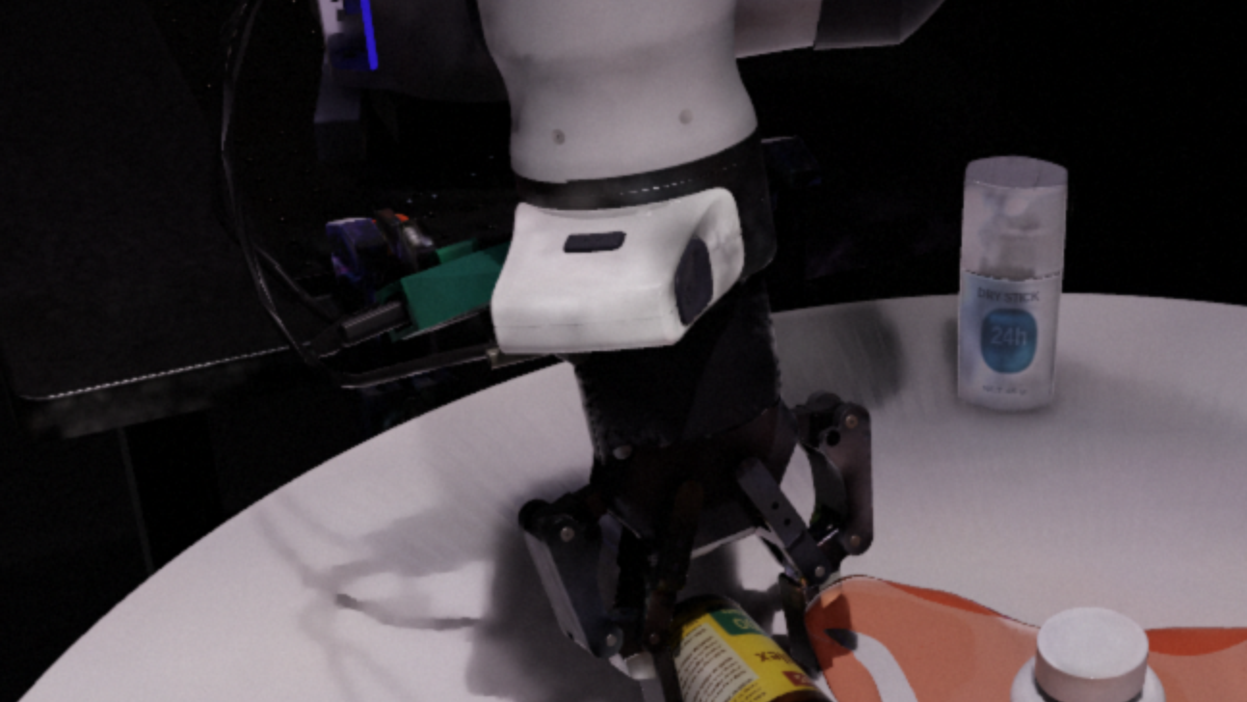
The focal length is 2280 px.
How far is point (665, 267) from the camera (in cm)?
74.3
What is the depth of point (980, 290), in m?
1.045
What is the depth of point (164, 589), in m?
1.007
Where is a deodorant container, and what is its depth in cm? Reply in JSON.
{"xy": [995, 324], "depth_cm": 105.3}
